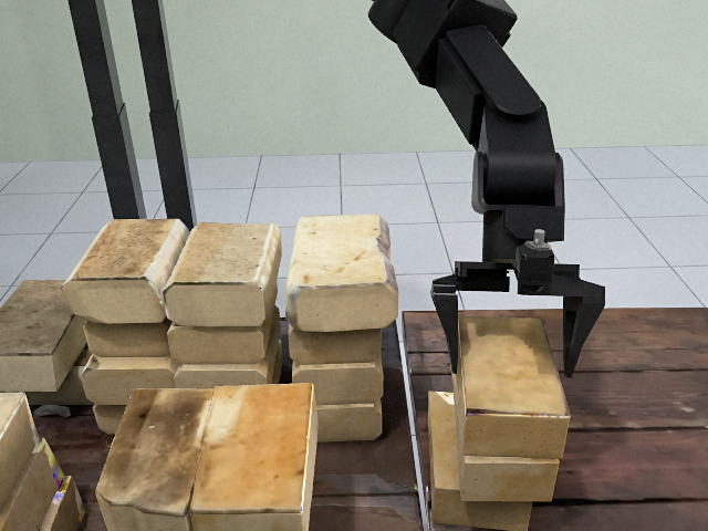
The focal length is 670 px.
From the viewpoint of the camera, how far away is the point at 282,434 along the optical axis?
532 millimetres

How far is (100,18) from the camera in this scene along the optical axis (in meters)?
1.065

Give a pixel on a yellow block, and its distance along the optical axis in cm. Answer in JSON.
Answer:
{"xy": [526, 401], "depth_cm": 56.1}

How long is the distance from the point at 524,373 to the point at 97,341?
42.2cm

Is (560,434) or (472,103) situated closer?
(560,434)

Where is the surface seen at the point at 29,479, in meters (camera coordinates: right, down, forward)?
(-0.273, 0.180, 0.566)

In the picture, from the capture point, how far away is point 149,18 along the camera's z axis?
1.068 meters

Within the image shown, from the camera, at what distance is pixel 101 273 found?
2.133ft

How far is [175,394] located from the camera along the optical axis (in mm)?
574

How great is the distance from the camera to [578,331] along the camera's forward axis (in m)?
0.582

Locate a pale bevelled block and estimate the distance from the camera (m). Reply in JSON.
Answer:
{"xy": [342, 268], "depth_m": 0.654}

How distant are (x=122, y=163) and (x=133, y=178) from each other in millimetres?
41

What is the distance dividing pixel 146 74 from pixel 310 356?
664mm

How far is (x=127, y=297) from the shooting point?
65.2cm

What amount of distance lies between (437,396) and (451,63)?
13.50 inches

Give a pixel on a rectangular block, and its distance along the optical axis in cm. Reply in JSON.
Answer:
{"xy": [508, 476], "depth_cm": 57.7}

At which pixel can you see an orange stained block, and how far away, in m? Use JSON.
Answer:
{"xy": [250, 471], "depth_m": 0.499}

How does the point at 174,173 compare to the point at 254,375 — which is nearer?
the point at 254,375

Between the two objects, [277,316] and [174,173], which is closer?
[277,316]

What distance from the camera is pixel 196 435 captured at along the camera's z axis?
20.96 inches

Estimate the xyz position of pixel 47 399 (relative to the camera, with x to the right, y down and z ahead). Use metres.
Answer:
(-0.352, 0.154, 0.773)

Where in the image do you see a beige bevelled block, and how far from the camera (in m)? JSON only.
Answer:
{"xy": [208, 281], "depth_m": 0.635}
